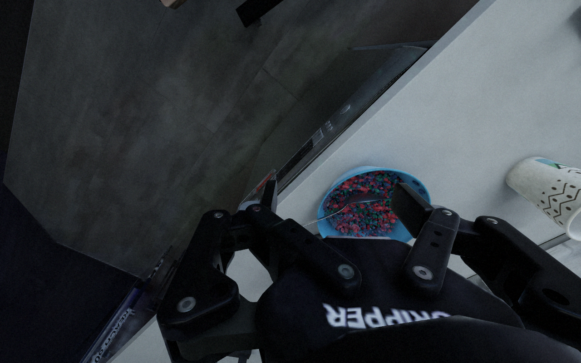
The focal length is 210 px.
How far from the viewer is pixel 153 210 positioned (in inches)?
61.22

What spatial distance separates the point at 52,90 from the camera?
1.140m

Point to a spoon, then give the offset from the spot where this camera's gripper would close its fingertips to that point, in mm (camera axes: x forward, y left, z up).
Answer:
[356, 198], offset (158, -70, -24)

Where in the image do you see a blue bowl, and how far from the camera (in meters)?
(402, 174), 0.316 meters

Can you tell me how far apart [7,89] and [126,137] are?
23.93 inches

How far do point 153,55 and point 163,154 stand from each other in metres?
0.538

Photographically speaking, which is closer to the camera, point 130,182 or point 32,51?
point 32,51

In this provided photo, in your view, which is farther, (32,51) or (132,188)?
(132,188)

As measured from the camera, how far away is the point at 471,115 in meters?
0.318

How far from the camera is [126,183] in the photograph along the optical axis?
4.723 feet

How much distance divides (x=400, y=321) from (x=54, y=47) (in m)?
1.682

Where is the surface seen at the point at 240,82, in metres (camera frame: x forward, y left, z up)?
(1.096, 0.256, 0.511)

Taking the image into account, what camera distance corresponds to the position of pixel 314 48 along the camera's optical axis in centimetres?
101.1

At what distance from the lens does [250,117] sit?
118.7 cm

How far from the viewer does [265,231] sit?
0.318ft

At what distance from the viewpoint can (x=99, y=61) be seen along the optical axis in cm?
106.3

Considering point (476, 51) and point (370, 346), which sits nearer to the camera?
point (370, 346)

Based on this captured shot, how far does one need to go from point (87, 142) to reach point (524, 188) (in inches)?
74.03

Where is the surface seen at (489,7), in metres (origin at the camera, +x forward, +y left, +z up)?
(0.254, -0.238, 0.207)
